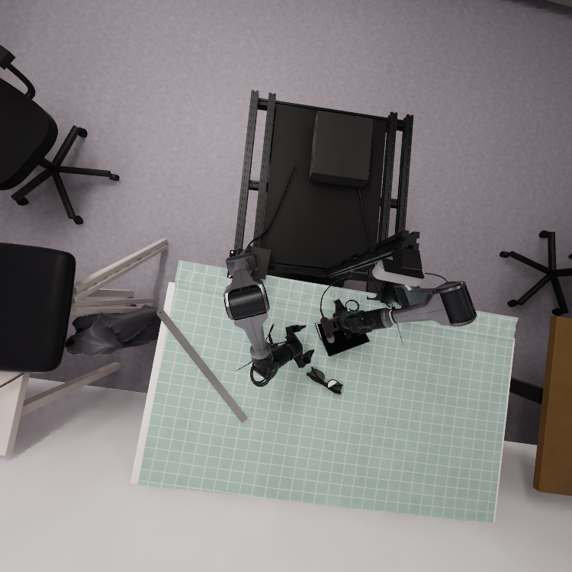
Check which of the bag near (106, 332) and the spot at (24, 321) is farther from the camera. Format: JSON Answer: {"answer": "bag near (106, 332)"}
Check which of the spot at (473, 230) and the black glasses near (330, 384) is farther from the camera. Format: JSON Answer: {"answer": "spot at (473, 230)"}
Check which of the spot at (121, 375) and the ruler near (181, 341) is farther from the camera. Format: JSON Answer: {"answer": "spot at (121, 375)"}
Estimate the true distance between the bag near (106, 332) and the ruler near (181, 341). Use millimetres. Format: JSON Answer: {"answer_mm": 359}
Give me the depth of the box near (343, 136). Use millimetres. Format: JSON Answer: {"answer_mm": 999}
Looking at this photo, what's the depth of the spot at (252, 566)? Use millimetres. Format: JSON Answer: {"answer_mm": 702}
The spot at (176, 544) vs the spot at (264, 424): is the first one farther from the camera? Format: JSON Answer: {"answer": false}
